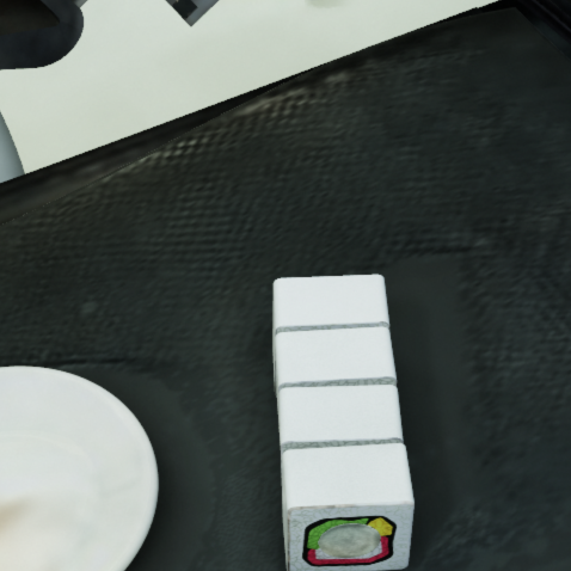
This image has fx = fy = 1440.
far object the spot at <218, 159> vs the spot at <565, 553>: the spot at <218, 159>
the spot at <200, 227> vs the spot at <298, 452> nearer: the spot at <298, 452>
closest to lens, the spot at <335, 335> or the spot at <404, 104>: the spot at <335, 335>
the spot at <218, 159> to the spot at <298, 452> straight line: 0.179 m
the spot at <430, 323> camera depth: 0.512 m
